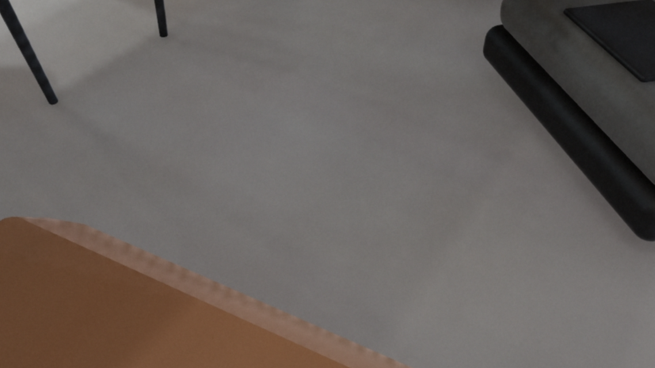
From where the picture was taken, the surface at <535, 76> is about 41.3in away.
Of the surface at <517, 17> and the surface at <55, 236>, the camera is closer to the surface at <55, 236>.
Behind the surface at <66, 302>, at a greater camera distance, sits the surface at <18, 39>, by 31.8in.
